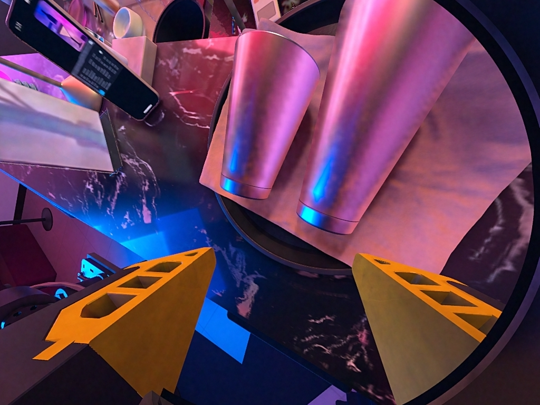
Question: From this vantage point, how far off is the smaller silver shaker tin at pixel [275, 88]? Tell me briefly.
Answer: Close to 13 centimetres.

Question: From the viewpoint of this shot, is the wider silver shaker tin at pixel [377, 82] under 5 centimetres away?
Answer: No.

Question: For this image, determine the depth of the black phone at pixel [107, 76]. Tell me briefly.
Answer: Approximately 25 centimetres.

